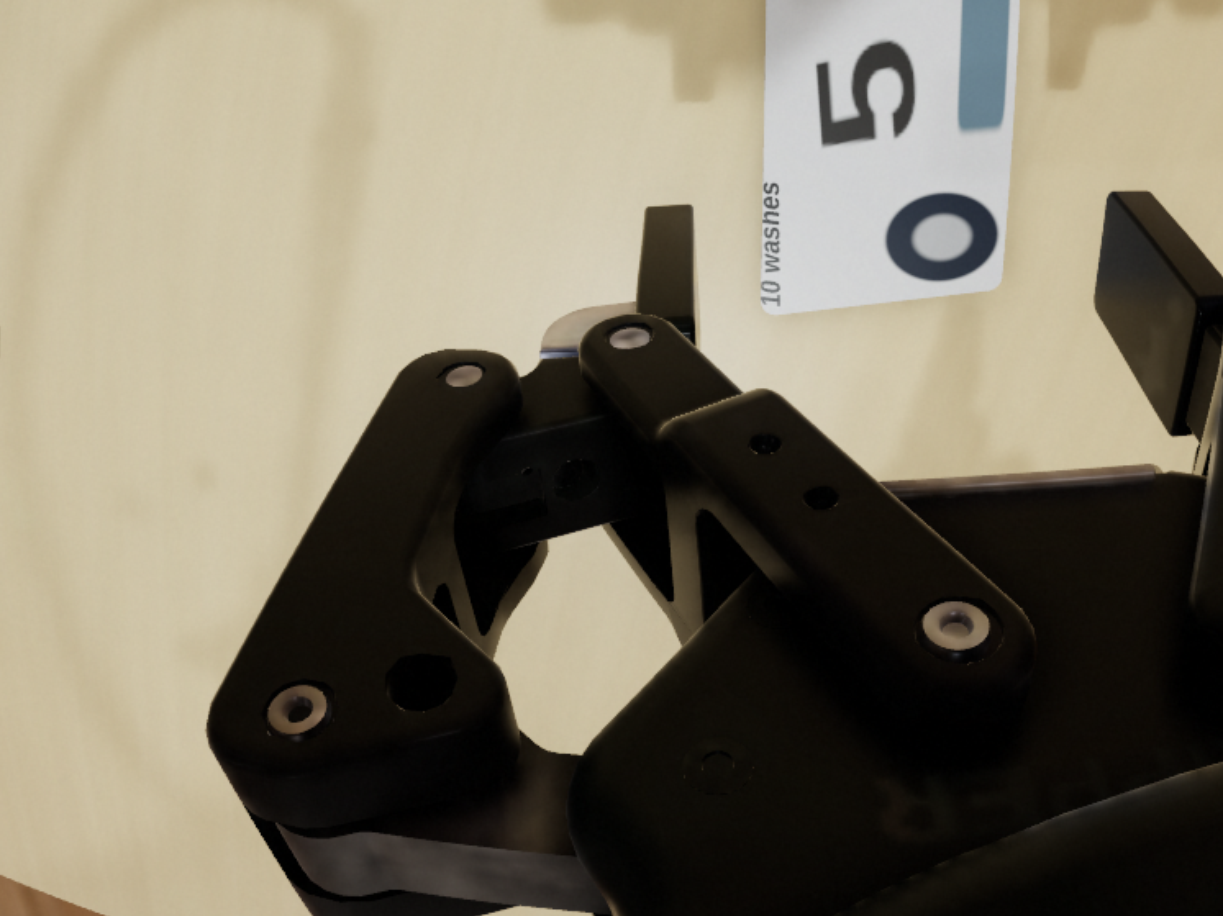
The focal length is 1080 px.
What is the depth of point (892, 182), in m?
0.210
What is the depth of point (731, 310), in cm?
22.3
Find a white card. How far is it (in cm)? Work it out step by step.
Pixel: (891, 122)
Endpoints: (764, 99), (1014, 103)
Size in the image = sqrt((1014 - 764)^2 + (103 - 99)^2) = 250 px
Actual size: about 4.9 cm
Depth = focal length * actual size / size in the image = 1080 * 4.9 / 250 = 21.2 cm
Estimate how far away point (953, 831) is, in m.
0.067
